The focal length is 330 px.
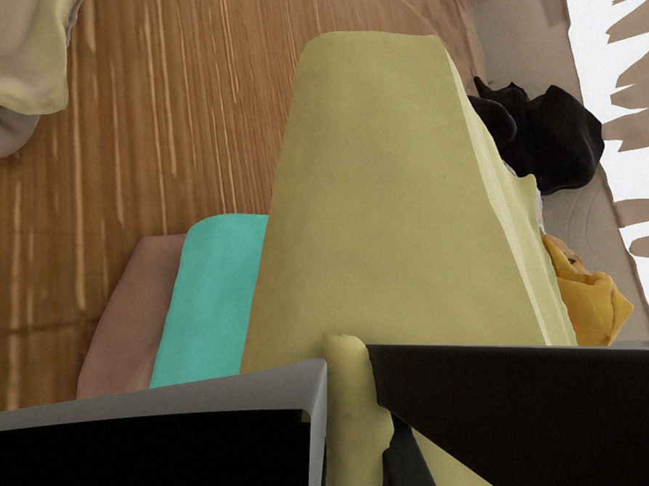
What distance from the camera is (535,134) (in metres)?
1.01

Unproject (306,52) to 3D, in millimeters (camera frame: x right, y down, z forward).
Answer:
(-7, -69, 121)

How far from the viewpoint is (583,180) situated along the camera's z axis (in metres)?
0.99

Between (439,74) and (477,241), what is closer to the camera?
(477,241)

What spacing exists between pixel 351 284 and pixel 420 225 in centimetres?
3.0

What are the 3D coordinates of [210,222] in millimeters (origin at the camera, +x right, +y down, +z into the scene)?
(-65, -11, 187)

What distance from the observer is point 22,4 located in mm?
158

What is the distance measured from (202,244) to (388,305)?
5.12 inches

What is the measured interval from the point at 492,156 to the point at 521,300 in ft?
0.42

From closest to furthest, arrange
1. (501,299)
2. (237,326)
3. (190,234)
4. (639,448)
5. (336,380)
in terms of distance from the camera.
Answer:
(639,448) < (336,380) < (501,299) < (237,326) < (190,234)

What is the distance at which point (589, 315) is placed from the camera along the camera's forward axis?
1.585 ft

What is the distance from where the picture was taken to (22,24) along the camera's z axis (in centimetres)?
15.7

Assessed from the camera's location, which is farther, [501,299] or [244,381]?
[501,299]

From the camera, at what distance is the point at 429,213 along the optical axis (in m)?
0.10

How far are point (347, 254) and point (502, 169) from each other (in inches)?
6.67

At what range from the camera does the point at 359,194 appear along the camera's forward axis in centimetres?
9.5

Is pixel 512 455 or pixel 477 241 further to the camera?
pixel 477 241

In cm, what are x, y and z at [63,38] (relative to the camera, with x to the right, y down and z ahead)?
(-13.1, -10.3, 16.5)

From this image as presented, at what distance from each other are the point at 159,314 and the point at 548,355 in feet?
0.63

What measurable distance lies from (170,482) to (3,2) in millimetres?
230

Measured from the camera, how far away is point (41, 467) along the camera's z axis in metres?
0.02

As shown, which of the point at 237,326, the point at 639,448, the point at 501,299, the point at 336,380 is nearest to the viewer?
the point at 639,448

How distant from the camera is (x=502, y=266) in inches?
3.92
